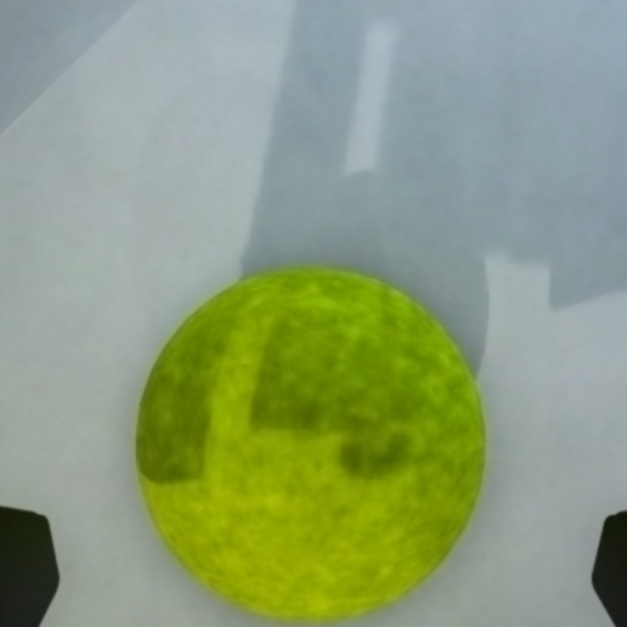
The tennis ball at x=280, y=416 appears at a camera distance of 8.6 centimeters.
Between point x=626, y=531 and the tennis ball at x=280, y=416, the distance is 4.6 centimeters.
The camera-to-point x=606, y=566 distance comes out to 7.8 centimeters.
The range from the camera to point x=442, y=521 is 9.4 centimeters.
